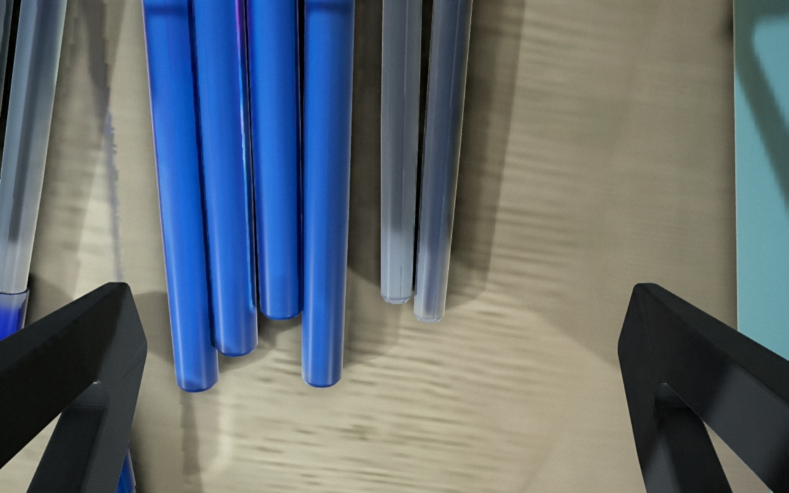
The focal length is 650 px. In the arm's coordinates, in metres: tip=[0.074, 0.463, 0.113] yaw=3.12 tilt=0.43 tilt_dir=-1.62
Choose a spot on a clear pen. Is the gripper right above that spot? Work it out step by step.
Clear pen: at (439, 189)
Spot straight below the gripper: (383, 234)
Gap right in the picture ~ 0.014 m
Gap up in the picture ~ 0.012 m
Picture right, in the arm's axes = (cos(yaw), sin(yaw)) = (cos(3.12), sin(3.12)) = (-1.000, 0.022)
Picture up, in the arm's axes = (-sin(yaw), cos(yaw)) = (-0.022, -1.000)
Move = gap right * picture right + gap up * picture up = 0.014 * (-1.000, 0.022) + 0.012 * (-0.022, -1.000) = (-0.014, -0.012) m
Goal = tip + move = (0.074, 0.463) + (-0.014, -0.012) = (0.060, 0.451) m
Distance to move = sqrt((-0.014)**2 + (-0.012)**2) = 0.018 m
Lined up (within 0.02 m)? 0.018 < 0.02, so yes
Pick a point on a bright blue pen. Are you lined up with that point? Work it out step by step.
Bright blue pen: at (264, 49)
Spot straight below the gripper: (383, 234)
Gap right in the picture ~ -0.027 m
Gap up in the picture ~ 0.044 m
Picture right, in the arm's axes = (cos(yaw), sin(yaw)) = (cos(3.12), sin(3.12)) = (-1.000, 0.022)
Picture up, in the arm's axes = (-sin(yaw), cos(yaw)) = (-0.022, -1.000)
Move = gap right * picture right + gap up * picture up = -0.027 * (-1.000, 0.022) + 0.044 * (-0.022, -1.000) = (0.026, -0.045) m
Goal = tip + move = (0.074, 0.463) + (0.026, -0.045) = (0.100, 0.418) m
Distance to move = sqrt(0.026**2 + (-0.045)**2) = 0.052 m
Lined up (within 0.02 m)? 0.052 >= 0.02, so no
